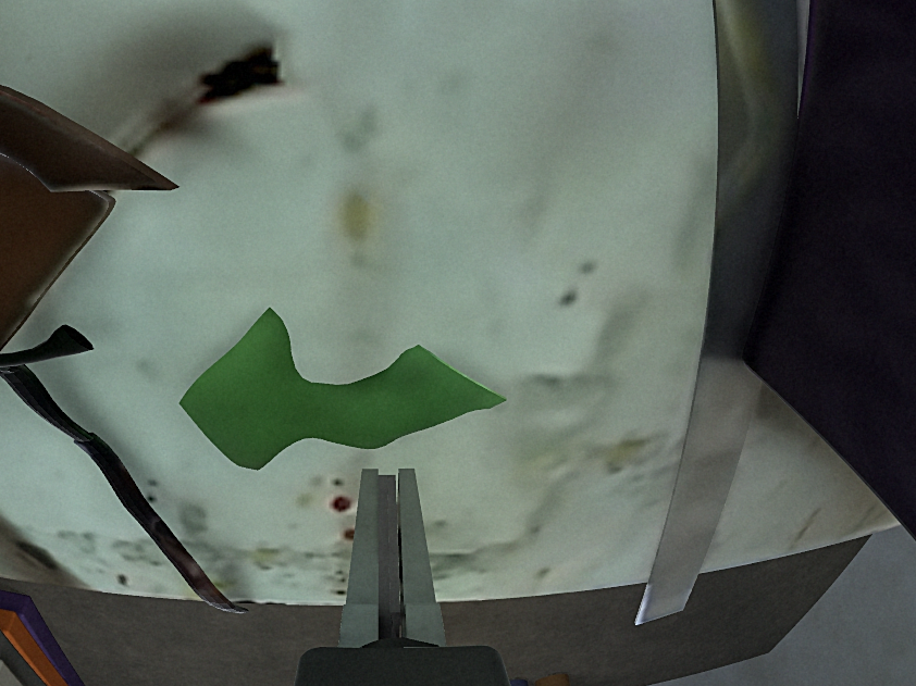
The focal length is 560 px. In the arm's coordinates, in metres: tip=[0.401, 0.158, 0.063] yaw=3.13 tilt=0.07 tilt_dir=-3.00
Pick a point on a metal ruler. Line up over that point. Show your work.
Metal ruler: pixel (753, 30)
Spot straight below the gripper: (377, 401)
Gap right in the picture ≈ 0.111 m
Gap up in the picture ≈ 0.124 m
Picture right, in the arm's axes = (cos(yaw), sin(yaw)) = (cos(3.13), sin(3.13)) = (-1.000, 0.012)
Picture up, in the arm's axes = (-sin(yaw), cos(yaw)) = (-0.012, -1.000)
Move = gap right × picture right + gap up × picture up = 0.111 × (-1.000, 0.012) + 0.124 × (-0.012, -1.000) = (-0.112, -0.123) m
Goal = tip + move = (0.401, 0.158) + (-0.112, -0.123) = (0.289, 0.035) m
Distance to move = √((-0.112)² + (-0.123)²) = 0.166 m
Lined up before moving (within 0.02 m)? 0.166 ≥ 0.02, so no
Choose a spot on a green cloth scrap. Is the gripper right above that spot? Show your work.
Green cloth scrap: pixel (258, 416)
Spot straight below the gripper: (377, 401)
Gap right in the picture ≈ -0.039 m
Gap up in the picture ≈ -0.004 m
Picture right, in the arm's axes = (cos(yaw), sin(yaw)) = (cos(3.13), sin(3.13)) = (-1.000, 0.012)
Picture up, in the arm's axes = (-sin(yaw), cos(yaw)) = (-0.012, -1.000)
Move = gap right × picture right + gap up × picture up = -0.039 × (-1.000, 0.012) + (-0.004) × (-0.012, -1.000) = (0.039, 0.004) m
Goal = tip + move = (0.401, 0.158) + (0.039, 0.004) = (0.440, 0.162) m
Distance to move = √(0.039² + 0.004²) = 0.039 m
Lined up (within 0.02 m)? 0.039 ≥ 0.02, so no
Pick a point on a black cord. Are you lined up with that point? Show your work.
Black cord: pixel (195, 573)
Spot straight below the gripper: (377, 401)
Gap right in the picture ≈ -0.071 m
Gap up in the picture ≈ -0.068 m
Picture right, in the arm's axes = (cos(yaw), sin(yaw)) = (cos(3.13), sin(3.13)) = (-1.000, 0.012)
Picture up, in the arm's axes = (-sin(yaw), cos(yaw)) = (-0.012, -1.000)
Move = gap right × picture right + gap up × picture up = -0.071 × (-1.000, 0.012) + (-0.068) × (-0.012, -1.000) = (0.072, 0.067) m
Goal = tip + move = (0.401, 0.158) + (0.072, 0.067) = (0.473, 0.225) m
Distance to move = √(0.072² + 0.067²) = 0.098 m
Lined up (within 0.02 m)? 0.098 ≥ 0.02, so no
